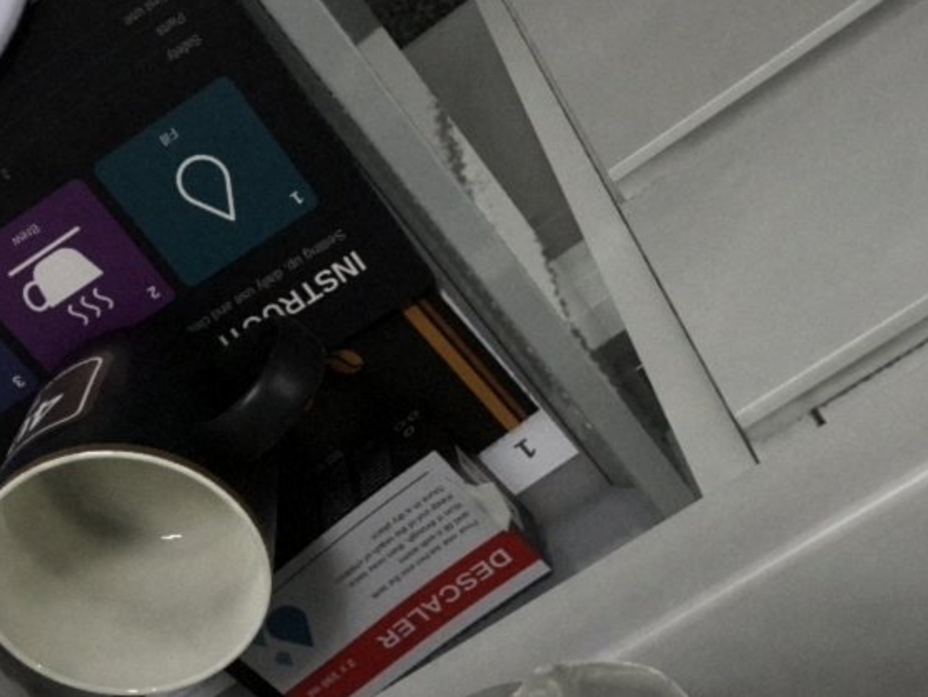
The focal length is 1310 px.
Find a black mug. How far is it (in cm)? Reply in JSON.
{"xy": [147, 537], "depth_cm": 47.7}
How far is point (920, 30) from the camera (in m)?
0.435
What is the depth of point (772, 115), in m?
0.456
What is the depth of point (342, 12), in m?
0.372
